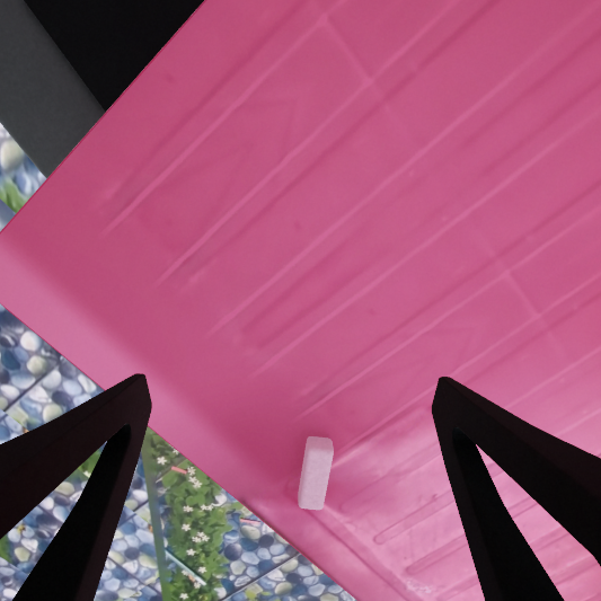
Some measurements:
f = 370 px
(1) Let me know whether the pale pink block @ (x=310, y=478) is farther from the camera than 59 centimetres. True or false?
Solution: false
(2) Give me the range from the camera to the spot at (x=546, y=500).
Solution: Maybe 6.9 centimetres.
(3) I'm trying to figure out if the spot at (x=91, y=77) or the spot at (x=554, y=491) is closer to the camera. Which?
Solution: It's the spot at (x=554, y=491).
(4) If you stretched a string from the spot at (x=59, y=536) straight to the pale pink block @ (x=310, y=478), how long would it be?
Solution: Roughly 17.4 centimetres in a straight line.
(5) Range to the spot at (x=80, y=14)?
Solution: About 41.2 centimetres.
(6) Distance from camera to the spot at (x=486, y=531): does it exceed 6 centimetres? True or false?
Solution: true
